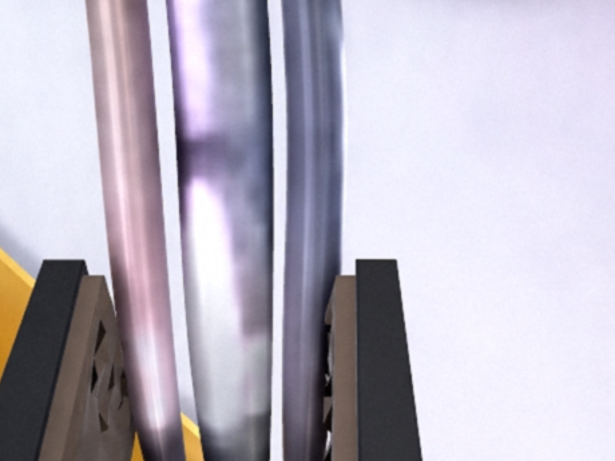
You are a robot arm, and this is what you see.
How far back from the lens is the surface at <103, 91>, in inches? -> 3.8 in
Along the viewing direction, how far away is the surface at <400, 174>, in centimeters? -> 20.1 cm
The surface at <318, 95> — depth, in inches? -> 3.8 in
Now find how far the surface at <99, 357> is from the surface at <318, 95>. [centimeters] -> 3.3 cm
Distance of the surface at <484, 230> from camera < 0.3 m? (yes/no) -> yes
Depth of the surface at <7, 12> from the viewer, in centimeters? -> 19.4 cm
